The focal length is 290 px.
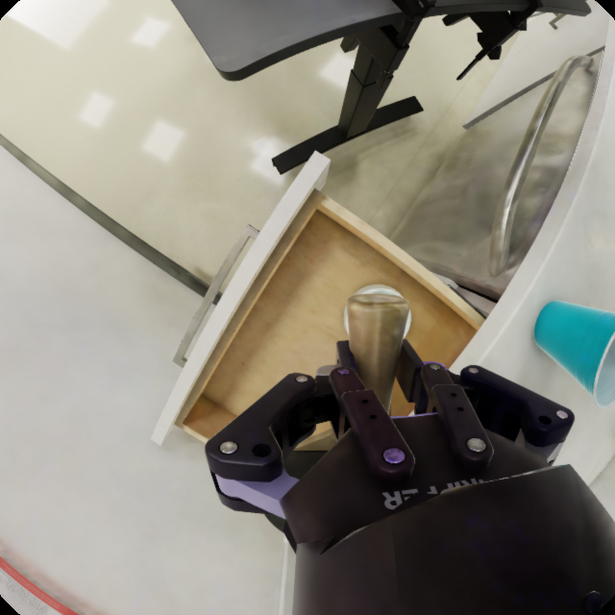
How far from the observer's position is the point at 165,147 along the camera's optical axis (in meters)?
0.992

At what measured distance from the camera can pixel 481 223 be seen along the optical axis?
0.440m

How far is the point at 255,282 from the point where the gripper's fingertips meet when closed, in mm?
200

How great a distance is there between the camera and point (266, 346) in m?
0.451

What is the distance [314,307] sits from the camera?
43.3 cm

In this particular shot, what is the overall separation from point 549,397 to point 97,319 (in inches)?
34.10

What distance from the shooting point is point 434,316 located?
0.432 meters

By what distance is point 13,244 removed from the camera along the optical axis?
488 mm

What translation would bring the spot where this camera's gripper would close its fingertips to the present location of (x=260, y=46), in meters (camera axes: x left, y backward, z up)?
(0.079, -0.011, 0.258)

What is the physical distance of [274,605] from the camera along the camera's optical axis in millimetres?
250

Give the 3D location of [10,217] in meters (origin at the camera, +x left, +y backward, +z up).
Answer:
(0.946, -0.540, 0.286)

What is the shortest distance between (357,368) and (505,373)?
249 millimetres

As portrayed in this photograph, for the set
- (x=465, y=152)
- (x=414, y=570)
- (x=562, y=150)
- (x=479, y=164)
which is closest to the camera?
(x=414, y=570)

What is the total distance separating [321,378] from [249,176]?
3.521 ft

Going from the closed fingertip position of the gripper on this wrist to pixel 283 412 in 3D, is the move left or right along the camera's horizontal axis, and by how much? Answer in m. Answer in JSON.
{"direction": "left", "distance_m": 0.046}

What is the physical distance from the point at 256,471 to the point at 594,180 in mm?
453

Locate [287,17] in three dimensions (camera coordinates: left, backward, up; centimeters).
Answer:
(1.8, -17.0, 26.5)

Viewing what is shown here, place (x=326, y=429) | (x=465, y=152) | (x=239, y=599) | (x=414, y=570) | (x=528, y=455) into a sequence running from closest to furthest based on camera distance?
(x=414, y=570)
(x=528, y=455)
(x=239, y=599)
(x=326, y=429)
(x=465, y=152)

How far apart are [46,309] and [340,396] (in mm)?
669

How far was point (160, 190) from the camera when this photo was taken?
3.417ft

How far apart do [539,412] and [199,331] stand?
0.841m

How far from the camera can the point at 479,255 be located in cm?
39.9

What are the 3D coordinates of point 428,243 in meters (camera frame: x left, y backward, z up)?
(-0.288, -0.641, 0.153)

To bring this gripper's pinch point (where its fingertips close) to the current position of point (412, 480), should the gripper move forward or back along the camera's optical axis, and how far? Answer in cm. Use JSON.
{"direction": "back", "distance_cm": 10.5}

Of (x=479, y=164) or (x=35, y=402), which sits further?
(x=479, y=164)

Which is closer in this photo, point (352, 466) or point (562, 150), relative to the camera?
point (352, 466)

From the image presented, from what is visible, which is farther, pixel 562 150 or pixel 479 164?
pixel 479 164
